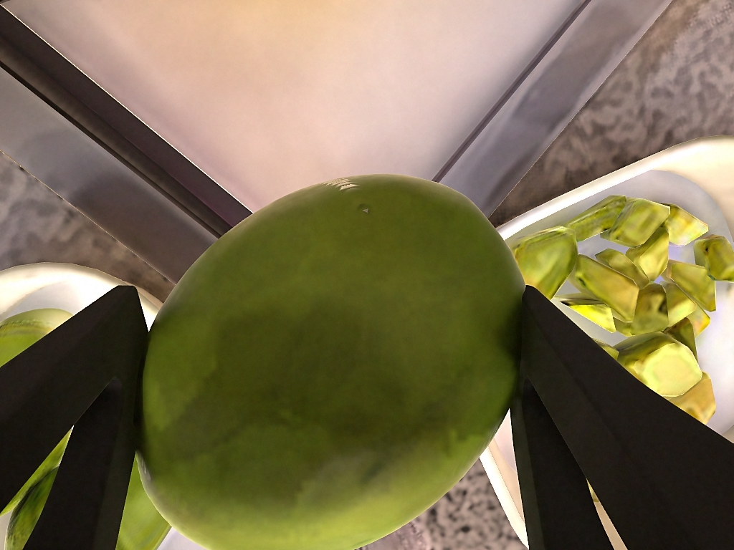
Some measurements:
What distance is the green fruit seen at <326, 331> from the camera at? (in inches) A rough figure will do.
About 4 inches from the camera.
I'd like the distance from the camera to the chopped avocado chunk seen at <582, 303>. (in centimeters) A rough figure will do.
Close to 25 centimeters.
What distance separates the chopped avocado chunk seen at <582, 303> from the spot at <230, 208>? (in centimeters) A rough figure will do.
Close to 15 centimeters.
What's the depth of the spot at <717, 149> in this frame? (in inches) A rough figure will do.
Somewhere near 9 inches.
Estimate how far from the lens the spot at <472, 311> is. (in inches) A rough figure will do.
Somewhere near 4 inches.
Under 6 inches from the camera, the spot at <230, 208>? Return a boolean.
false
